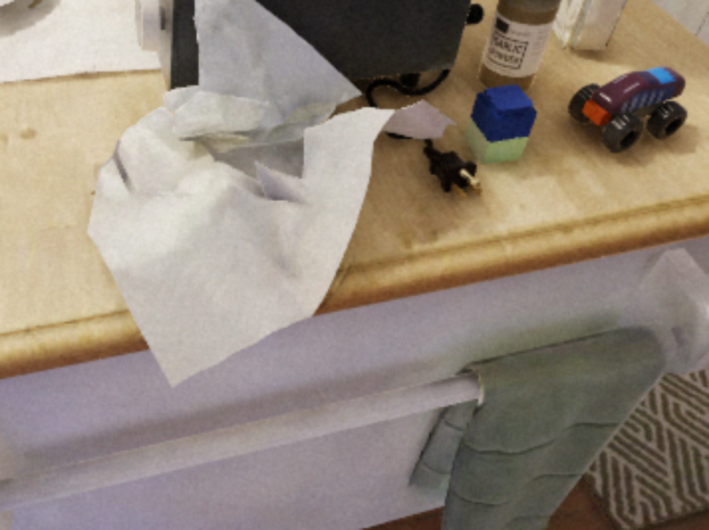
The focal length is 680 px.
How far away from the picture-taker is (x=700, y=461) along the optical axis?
4.600 feet

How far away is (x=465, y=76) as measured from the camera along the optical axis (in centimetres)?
59.7

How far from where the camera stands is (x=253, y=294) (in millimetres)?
378

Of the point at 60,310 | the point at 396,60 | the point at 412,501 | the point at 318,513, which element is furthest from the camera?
the point at 412,501

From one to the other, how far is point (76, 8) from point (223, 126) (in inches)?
11.85

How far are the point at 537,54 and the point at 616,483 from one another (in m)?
1.03

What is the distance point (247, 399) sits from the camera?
1.722ft

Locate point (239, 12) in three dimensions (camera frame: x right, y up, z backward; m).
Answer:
(-0.073, 0.157, -0.422)

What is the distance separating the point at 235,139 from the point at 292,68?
0.07m

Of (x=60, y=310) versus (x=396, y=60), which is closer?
(x=60, y=310)

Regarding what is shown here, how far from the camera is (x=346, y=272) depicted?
43.4cm

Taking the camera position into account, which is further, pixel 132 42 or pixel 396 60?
pixel 132 42

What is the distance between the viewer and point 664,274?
57.2cm

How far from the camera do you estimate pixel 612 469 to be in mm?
1365

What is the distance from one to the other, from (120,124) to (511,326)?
352mm

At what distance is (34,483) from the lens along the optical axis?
404 millimetres

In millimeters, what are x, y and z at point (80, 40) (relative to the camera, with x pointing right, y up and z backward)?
(-239, 196, -571)
